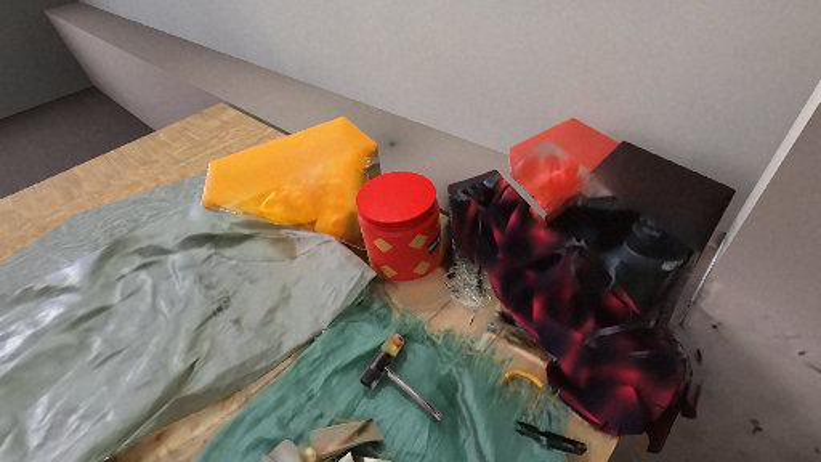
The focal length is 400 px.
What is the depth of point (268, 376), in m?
0.727
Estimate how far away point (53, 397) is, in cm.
72.9
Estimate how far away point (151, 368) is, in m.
0.750
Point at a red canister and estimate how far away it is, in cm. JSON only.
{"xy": [384, 206], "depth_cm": 76.8}
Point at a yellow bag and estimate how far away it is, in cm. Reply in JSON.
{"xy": [299, 170], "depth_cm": 92.4}
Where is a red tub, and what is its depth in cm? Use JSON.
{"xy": [420, 244], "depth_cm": 78.7}
